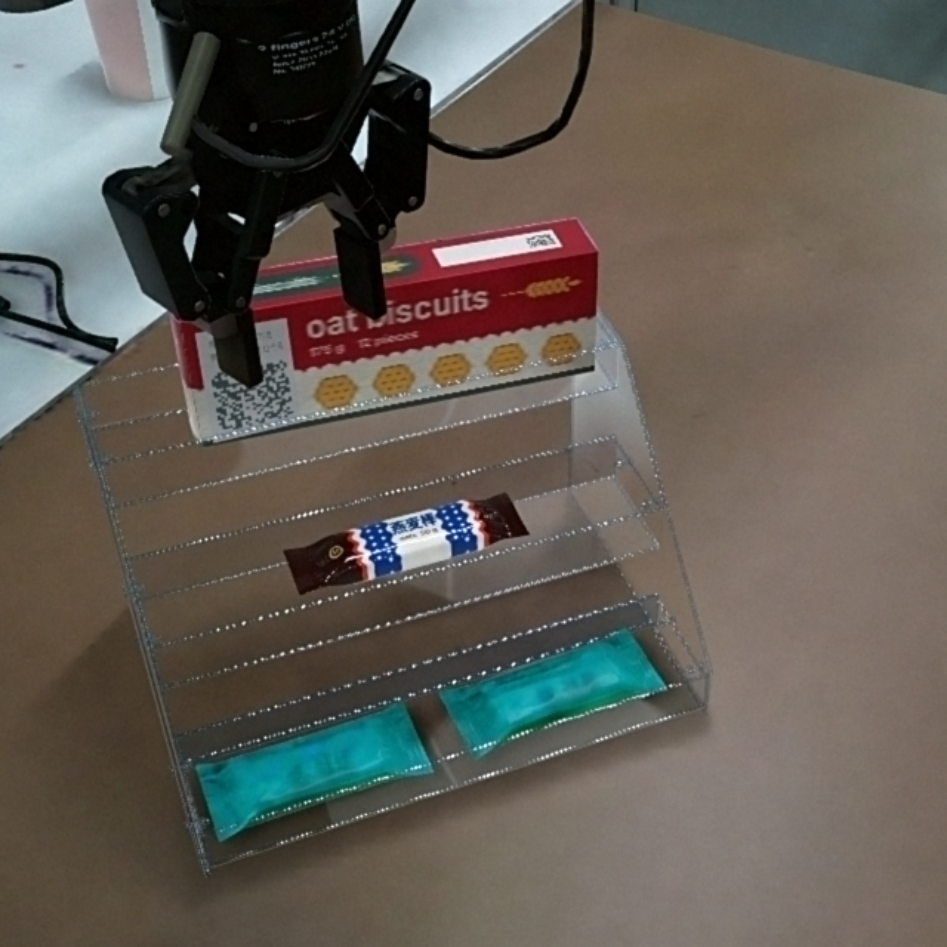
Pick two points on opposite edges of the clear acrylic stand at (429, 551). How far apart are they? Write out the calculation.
Actual size ≈ 31.4 cm
Opposite edges: (136, 631), (664, 489)
Apparent size = √((664 − 136)² + (631 − 489)²) = 547 px
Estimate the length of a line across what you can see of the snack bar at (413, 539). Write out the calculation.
Actual size ≈ 13.9 cm
Opposite edges: (291, 573), (517, 512)
Apparent size = √((517 − 291)² + (573 − 512)²) = 234 px
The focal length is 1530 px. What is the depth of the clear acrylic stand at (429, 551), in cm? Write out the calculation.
Distance = focal length × actual size ÷ apparent size = 1530 × 31.4 ÷ 547 = 87.8 cm
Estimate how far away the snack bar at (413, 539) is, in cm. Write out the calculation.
Distance = focal length × actual size ÷ apparent size = 1530 × 13.9 ÷ 234 = 90.9 cm
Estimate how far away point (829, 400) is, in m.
1.168
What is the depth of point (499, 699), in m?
0.902
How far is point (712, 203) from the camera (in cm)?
137.2
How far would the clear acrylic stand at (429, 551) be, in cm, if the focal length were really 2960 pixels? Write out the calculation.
Distance = focal length × actual size ÷ apparent size = 2960 × 31.4 ÷ 547 = 169.9 cm
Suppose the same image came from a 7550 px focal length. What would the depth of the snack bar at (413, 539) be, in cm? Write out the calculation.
Distance = focal length × actual size ÷ apparent size = 7550 × 13.9 ÷ 234 = 448.5 cm
